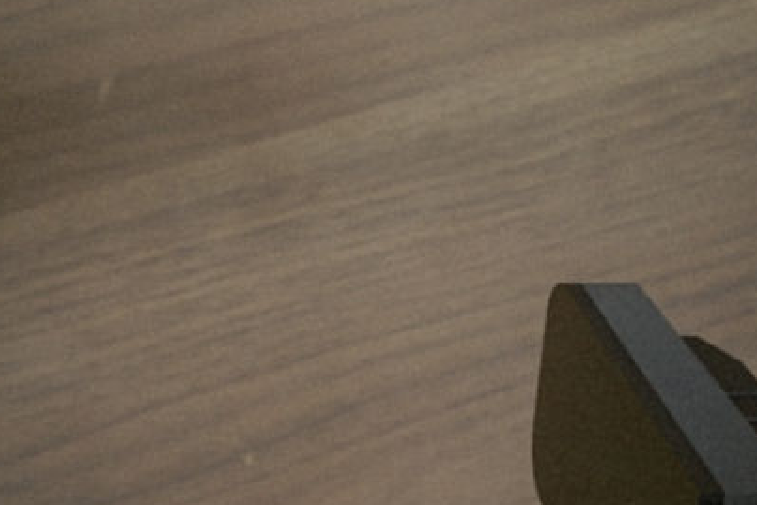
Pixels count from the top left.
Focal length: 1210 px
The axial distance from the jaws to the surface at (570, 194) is 156 mm.
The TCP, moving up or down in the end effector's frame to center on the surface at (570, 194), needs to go 36 mm down.
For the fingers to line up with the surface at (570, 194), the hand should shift 81 mm to the right.
